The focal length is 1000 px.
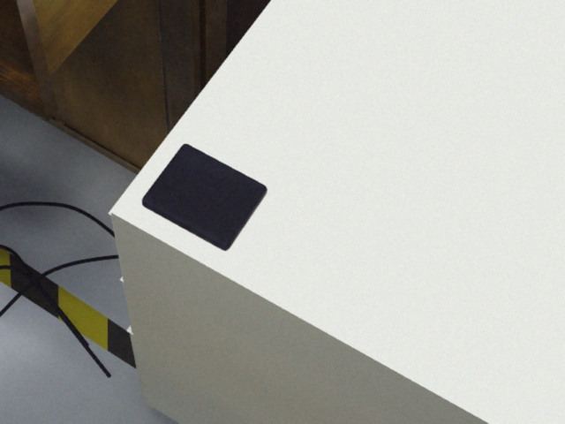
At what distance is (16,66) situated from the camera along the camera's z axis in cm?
70.8

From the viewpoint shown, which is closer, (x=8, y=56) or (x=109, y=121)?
(x=8, y=56)

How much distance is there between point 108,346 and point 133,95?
0.308 m

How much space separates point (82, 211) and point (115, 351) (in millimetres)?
194

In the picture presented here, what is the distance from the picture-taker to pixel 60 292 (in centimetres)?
123.1

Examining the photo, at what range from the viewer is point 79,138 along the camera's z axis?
4.214 ft

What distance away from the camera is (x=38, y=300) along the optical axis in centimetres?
122.5

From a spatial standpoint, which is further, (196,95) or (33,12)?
(196,95)

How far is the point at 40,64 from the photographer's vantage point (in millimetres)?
701

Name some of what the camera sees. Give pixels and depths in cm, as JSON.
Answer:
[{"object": "flat black square", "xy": [198, 192], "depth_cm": 72.5}]

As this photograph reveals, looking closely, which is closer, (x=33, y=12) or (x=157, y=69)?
(x=33, y=12)

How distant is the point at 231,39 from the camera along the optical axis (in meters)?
1.044

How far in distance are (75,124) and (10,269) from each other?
20.0 cm

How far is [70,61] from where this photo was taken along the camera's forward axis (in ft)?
3.732

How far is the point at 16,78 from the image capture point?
0.726 m

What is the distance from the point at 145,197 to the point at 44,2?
153 mm

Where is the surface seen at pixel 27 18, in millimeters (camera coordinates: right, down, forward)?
(-168, -127, 655)

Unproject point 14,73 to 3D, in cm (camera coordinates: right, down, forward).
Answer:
(-19.3, -10.0, 71.9)
